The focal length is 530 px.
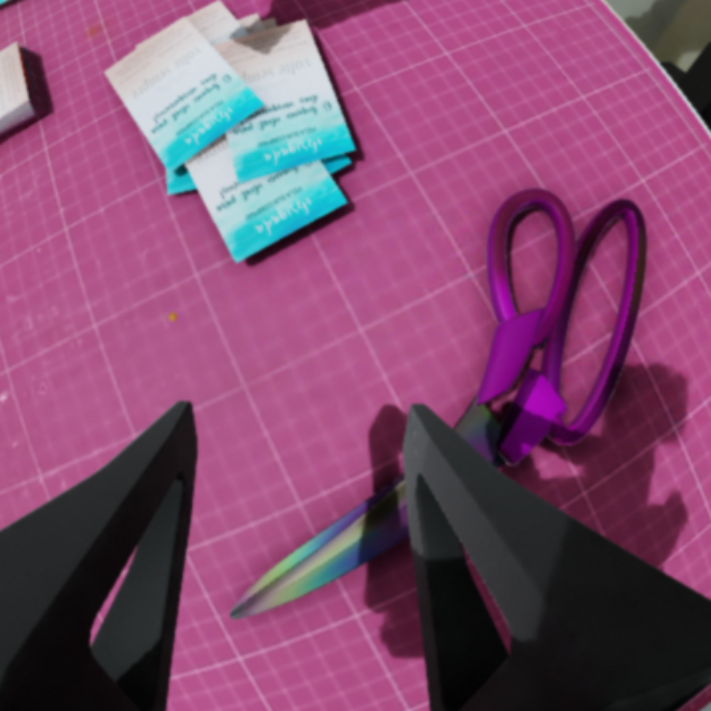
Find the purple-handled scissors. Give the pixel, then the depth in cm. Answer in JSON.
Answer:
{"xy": [543, 403], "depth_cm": 19.0}

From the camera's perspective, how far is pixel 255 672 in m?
0.19

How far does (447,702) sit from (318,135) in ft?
0.66

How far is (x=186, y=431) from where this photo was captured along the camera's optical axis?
10.1 centimetres

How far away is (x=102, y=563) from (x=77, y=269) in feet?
0.61

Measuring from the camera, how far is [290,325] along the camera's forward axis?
20.5 cm

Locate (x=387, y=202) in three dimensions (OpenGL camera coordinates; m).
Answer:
(0.014, 0.063, -0.212)

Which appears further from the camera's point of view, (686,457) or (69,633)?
(686,457)

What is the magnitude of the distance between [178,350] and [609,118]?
0.23 m

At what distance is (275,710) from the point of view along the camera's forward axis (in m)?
0.18

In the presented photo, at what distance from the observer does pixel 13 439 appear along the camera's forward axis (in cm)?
19.8

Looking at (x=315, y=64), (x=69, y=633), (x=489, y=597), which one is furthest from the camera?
(x=315, y=64)

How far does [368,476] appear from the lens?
19.8 centimetres

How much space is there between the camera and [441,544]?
0.10 m

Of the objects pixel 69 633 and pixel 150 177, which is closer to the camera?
pixel 69 633

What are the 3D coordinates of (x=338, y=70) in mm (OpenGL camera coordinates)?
(-6, 132, -221)

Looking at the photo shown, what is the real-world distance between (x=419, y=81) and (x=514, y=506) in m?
0.21

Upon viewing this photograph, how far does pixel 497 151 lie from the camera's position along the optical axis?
0.21 m
